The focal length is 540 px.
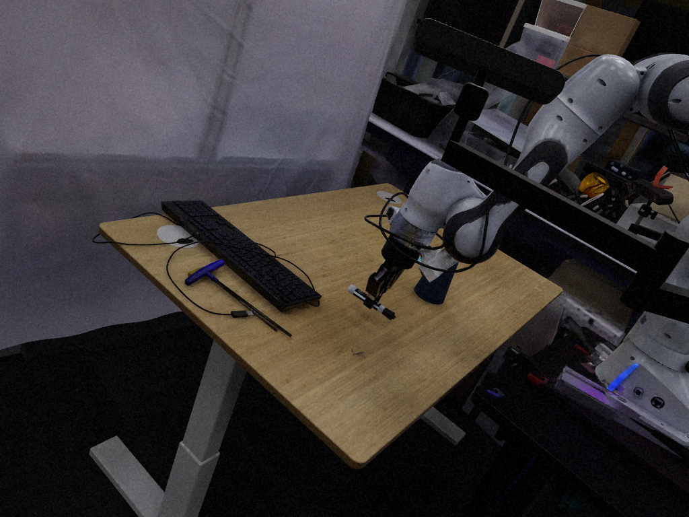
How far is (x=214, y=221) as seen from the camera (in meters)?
1.325

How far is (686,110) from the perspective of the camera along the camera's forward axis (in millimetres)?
814

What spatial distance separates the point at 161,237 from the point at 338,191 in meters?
0.773

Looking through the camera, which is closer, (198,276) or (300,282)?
(198,276)

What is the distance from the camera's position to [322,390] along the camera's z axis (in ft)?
3.180

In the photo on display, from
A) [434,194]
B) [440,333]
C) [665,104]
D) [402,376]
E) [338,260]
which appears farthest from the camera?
[338,260]

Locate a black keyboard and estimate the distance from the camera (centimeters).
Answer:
(247, 265), 119.5 centimeters

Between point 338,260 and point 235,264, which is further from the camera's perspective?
point 338,260

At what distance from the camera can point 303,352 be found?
1042 millimetres

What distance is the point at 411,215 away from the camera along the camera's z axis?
1050 millimetres

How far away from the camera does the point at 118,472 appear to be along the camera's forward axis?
4.781ft

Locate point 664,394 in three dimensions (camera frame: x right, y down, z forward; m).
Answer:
(0.612, 0.259, 1.037)

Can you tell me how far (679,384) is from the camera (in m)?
1.029

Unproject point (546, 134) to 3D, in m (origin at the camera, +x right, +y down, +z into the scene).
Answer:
(0.340, -0.209, 0.913)

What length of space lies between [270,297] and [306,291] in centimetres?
9.4

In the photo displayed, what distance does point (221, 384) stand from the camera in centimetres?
113.0

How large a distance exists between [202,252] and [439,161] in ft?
1.853

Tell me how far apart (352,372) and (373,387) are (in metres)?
0.049
